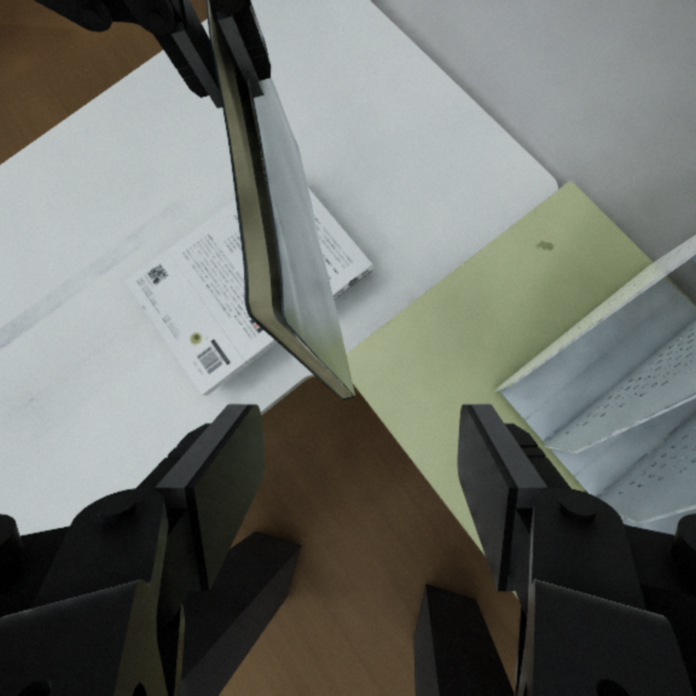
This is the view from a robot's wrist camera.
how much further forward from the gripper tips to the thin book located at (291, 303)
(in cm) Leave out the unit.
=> 4.7
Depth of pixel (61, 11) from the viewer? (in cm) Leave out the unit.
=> 12.9
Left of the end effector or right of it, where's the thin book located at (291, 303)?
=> left
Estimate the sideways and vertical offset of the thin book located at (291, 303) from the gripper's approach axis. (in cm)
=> left by 2.5 and up by 2.7
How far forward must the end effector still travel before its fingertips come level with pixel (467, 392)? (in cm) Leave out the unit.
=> 36.7
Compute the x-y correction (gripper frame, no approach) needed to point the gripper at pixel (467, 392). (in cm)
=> right by 11.4 and down by 14.0
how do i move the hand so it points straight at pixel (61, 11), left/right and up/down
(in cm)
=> left by 9.6 and up by 11.9
